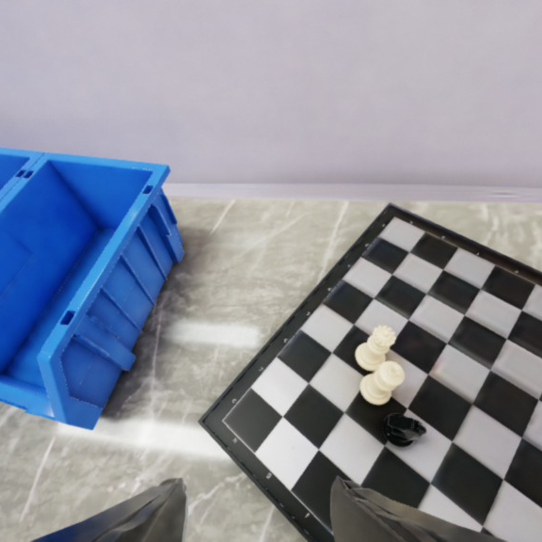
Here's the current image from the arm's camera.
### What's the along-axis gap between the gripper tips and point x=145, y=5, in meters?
Estimated 0.284 m.

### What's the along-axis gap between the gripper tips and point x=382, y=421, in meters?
Estimated 0.148 m.

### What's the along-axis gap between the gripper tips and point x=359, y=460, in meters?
Estimated 0.128 m.

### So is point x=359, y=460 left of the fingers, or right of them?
Hmm, right.

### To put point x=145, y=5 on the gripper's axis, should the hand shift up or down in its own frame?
It's up in the gripper's frame.

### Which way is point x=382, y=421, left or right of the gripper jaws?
For point x=382, y=421, it's right.

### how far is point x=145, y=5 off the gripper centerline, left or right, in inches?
Should be 3.7 in left.

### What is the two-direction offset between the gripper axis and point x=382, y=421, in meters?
It's 0.106 m right and 0.122 m down in the gripper's frame.

